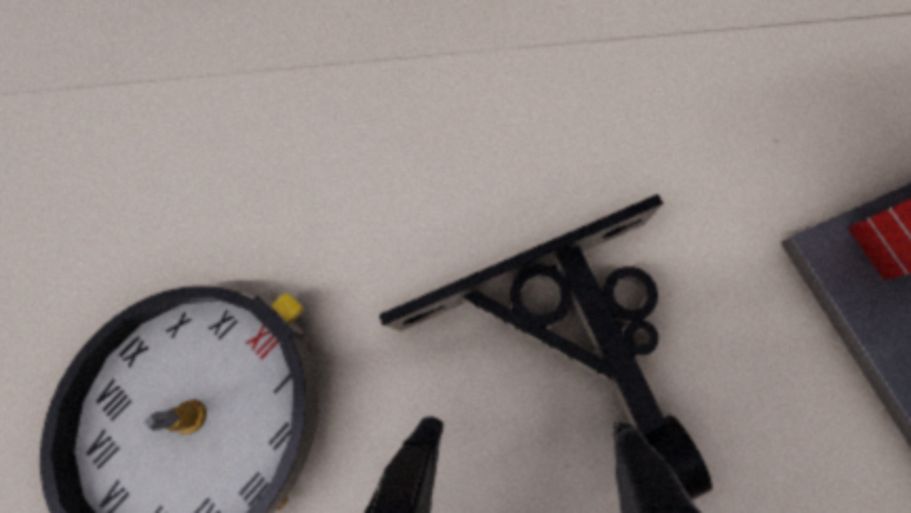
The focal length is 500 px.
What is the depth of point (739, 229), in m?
0.22
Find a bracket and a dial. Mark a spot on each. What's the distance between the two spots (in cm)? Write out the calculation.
Bracket: pixel (574, 262), depth ≈ 19.4 cm
Dial: pixel (142, 433), depth ≈ 18.7 cm
Gap in the image plane ≈ 17.5 cm
Depth gap = 19.4 − 18.7 = 0.7 cm
Straight-line distance = √(gap in the image plane² + depth gap²) = √(17.5² + 0.7²) = 17.5 cm
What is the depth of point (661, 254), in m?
0.21
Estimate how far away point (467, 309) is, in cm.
21.1
